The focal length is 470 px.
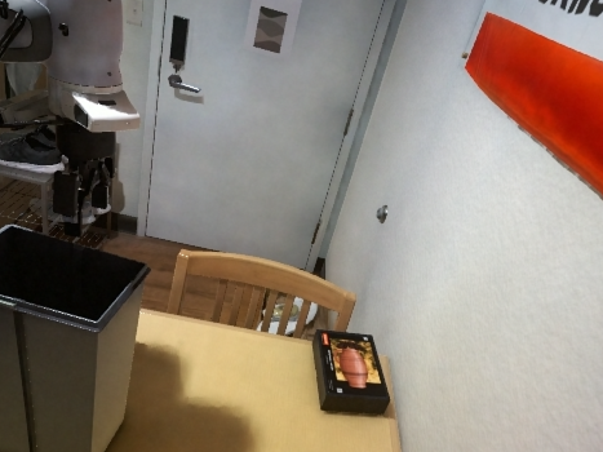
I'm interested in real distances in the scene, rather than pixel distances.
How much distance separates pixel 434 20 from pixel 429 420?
124.0 centimetres

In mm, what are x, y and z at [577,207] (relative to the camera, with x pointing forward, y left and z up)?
(596, -363, 24)

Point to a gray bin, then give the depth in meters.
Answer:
[17, 336], 0.649 meters

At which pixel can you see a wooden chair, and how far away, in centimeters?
(332, 295), 121.7 centimeters

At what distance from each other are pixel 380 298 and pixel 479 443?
728 millimetres

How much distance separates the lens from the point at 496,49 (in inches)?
37.74

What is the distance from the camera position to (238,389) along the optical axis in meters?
1.007

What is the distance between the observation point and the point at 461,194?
98.5cm

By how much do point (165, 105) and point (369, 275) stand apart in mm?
1371

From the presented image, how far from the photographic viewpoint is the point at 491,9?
1.044m

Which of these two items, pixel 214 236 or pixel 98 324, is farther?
pixel 214 236

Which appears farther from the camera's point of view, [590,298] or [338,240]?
[338,240]

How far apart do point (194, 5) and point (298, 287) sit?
4.902 feet

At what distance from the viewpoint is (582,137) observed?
23.86 inches

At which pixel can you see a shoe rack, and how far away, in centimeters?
(31, 177), 178.7 centimeters

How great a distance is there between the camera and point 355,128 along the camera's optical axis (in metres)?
2.340

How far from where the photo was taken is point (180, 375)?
1007mm

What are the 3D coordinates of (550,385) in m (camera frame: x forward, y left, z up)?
(0.574, -0.314, -0.201)

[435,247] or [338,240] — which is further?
[338,240]

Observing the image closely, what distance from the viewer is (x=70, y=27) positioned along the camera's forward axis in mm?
568

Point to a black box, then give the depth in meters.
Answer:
(345,373), 1.039 meters
